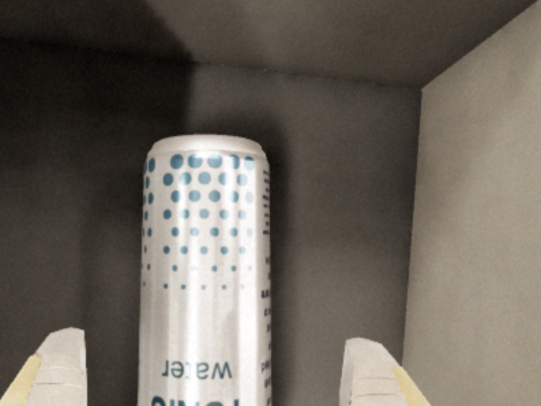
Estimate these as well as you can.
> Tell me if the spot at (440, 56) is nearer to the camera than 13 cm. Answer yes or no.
no
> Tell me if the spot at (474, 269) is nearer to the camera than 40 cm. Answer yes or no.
yes
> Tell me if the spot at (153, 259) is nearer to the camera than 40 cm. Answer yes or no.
yes
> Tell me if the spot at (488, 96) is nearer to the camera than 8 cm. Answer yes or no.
no
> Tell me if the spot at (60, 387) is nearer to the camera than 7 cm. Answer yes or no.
no
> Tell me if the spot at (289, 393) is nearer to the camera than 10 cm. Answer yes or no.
no
